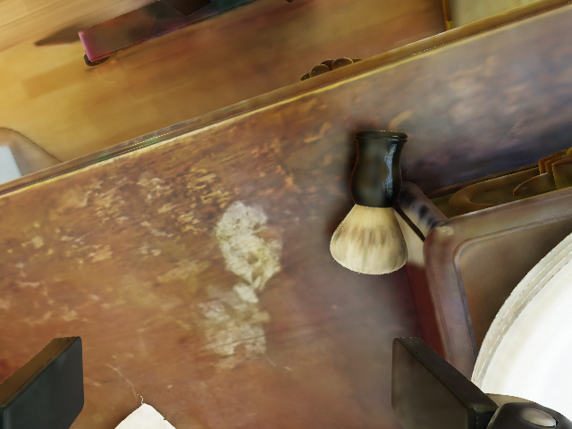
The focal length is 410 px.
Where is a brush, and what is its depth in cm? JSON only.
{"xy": [371, 250], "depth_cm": 28.4}
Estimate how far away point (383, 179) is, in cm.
28.3
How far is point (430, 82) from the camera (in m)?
0.297
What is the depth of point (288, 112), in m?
0.316
